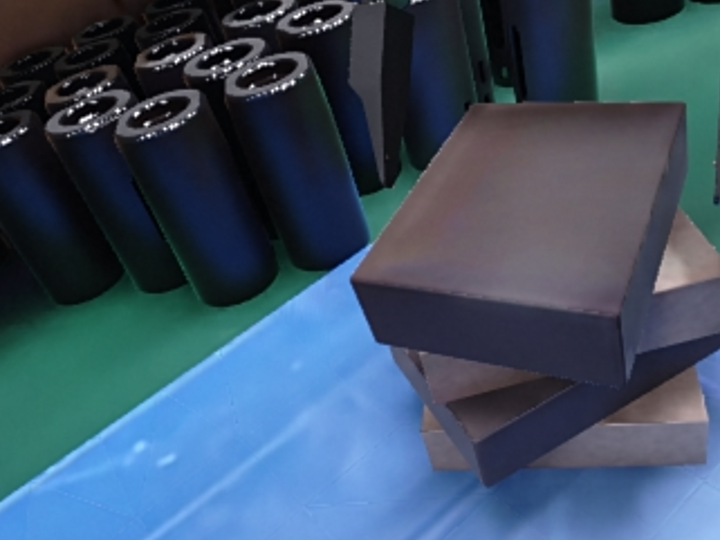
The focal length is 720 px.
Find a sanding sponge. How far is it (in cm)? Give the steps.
Location: (586, 222)
Endpoints: (404, 199), (665, 247)
Apparent size = sqrt((665 - 404)^2 + (247 - 199)^2) = 265 px
Actual size: about 8.0 cm
Depth = focal length * actual size / apparent size = 720 * 8.0 / 265 = 21.7 cm
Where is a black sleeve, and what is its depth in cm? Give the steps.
Location: (297, 155)
Endpoints: (259, 60), (340, 264)
Apparent size = sqrt((340 - 259)^2 + (264 - 60)^2) = 219 px
Actual size: about 11.1 cm
Depth = focal length * actual size / apparent size = 720 * 11.1 / 219 = 36.5 cm
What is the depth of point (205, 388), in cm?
33.8
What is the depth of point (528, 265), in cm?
19.0
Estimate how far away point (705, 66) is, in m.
0.460
